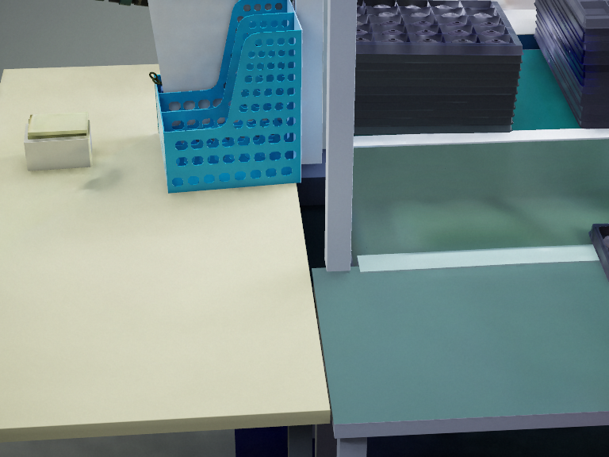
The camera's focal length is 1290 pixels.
- So is the stacked trays located at (396,68) further from the camera than 400 centimetres, would you say? Answer in JSON.
- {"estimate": false}
- Say the depth of the spot at (297,26). I need it in cm. Answer in JSON.
- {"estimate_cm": 228}
- The spot at (390,428) is how far from the camera, in cm? Answer in JSON.
- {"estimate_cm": 184}
- How far does the stacked trays located at (396,68) sit from the blue file basket located at (262,81), in cm? Answer in JSON.
- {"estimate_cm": 34}
- Report the depth value at the blue file basket located at (262,81). I need it in cm. Answer in JSON.
- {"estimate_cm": 228}
